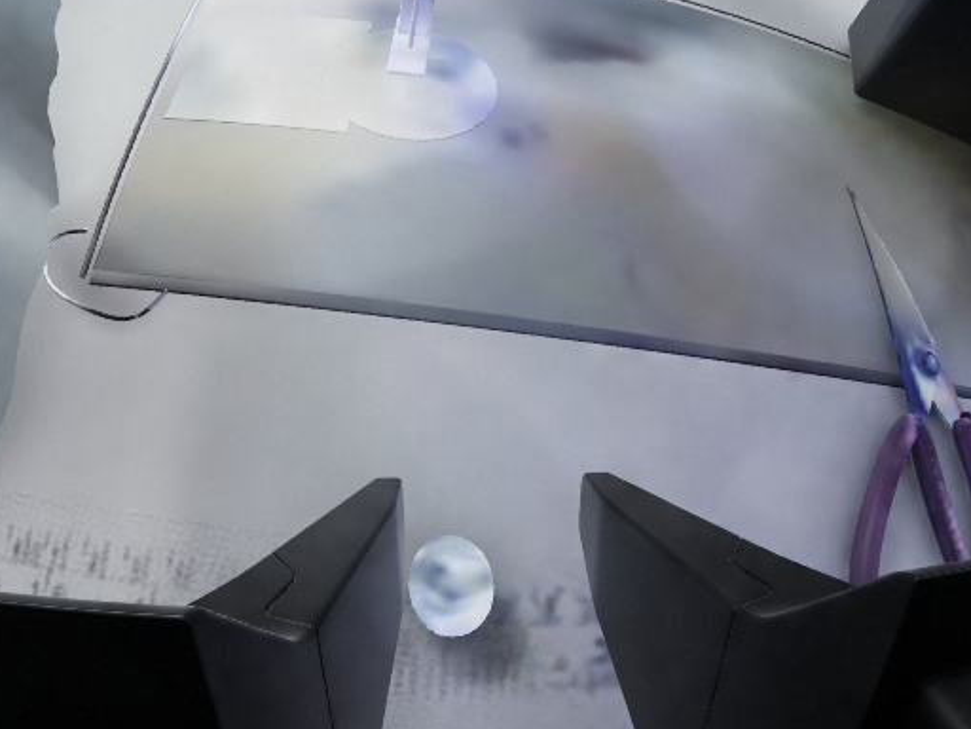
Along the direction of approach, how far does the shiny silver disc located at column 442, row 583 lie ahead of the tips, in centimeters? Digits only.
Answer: 2.0
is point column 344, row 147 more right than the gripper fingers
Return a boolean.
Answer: False
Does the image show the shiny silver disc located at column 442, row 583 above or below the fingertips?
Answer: Below
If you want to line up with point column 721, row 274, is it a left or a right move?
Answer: right
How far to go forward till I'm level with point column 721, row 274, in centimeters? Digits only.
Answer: 9.6
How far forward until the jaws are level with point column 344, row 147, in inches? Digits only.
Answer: 4.2
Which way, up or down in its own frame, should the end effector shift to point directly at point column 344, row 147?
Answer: up
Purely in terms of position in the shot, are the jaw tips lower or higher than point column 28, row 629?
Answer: Higher
